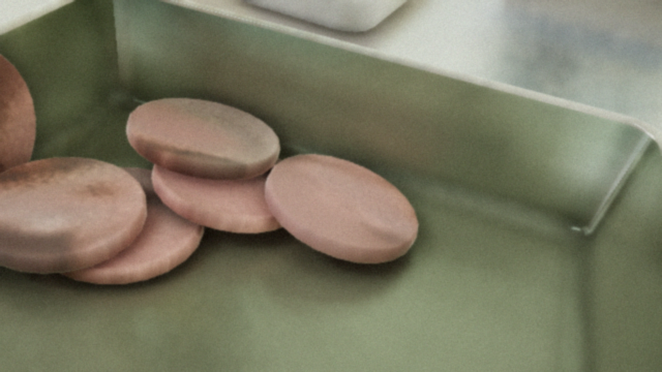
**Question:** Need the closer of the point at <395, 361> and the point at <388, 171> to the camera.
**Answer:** Closer: the point at <395, 361>

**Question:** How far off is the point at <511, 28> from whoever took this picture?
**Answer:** It's roughly 0.482 metres from the lens.

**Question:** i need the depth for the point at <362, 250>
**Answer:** 0.231 metres, roughly.

